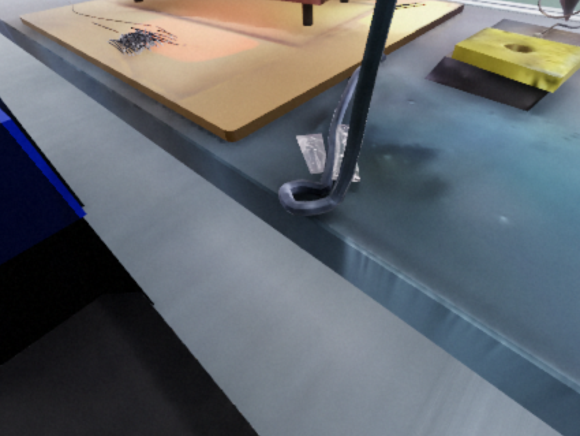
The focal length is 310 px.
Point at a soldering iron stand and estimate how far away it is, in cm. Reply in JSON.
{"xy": [502, 88], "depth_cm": 22.3}
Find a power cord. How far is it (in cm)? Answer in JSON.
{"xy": [354, 145], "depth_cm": 12.9}
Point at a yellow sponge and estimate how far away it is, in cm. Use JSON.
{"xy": [535, 67], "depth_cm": 20.4}
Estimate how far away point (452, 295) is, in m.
0.122
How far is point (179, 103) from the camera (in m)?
0.221
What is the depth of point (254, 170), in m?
0.180
